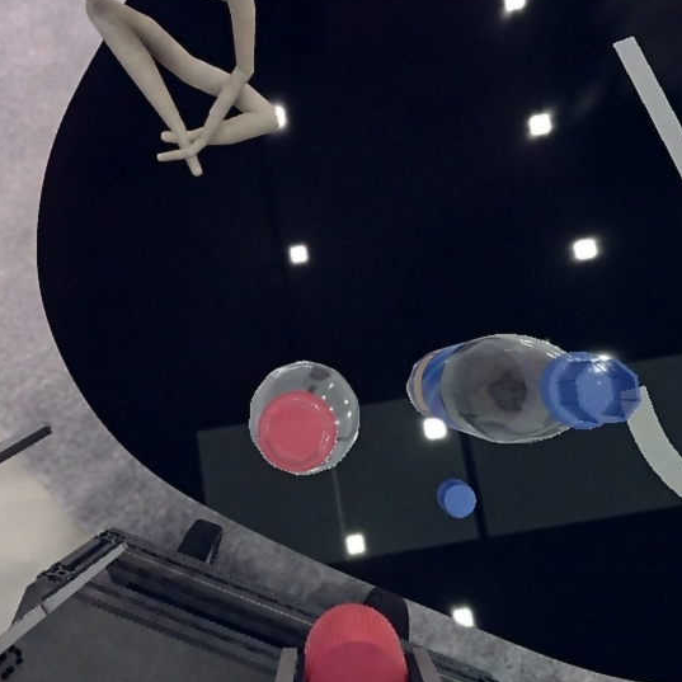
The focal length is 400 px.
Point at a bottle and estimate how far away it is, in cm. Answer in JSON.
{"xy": [320, 403], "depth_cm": 15.8}
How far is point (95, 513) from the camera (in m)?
0.727
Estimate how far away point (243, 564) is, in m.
0.718
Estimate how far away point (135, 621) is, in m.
0.356
